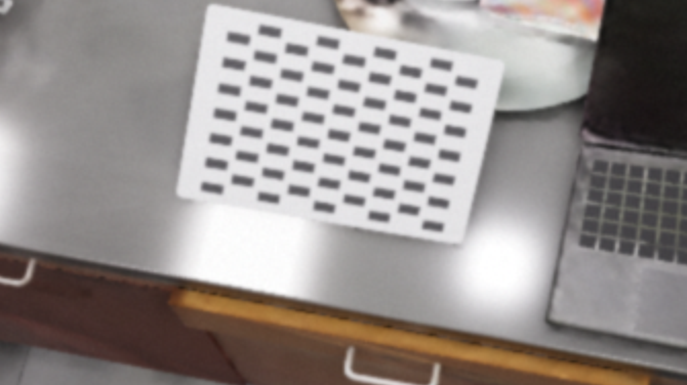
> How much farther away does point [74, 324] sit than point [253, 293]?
50.5 centimetres.
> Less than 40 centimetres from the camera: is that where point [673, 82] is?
No.
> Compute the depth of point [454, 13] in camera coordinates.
107.4 centimetres.
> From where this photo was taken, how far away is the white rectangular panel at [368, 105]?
99.0 centimetres.
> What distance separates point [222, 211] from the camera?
99.9 centimetres.
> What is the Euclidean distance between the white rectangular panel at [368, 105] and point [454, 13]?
17.0 centimetres.
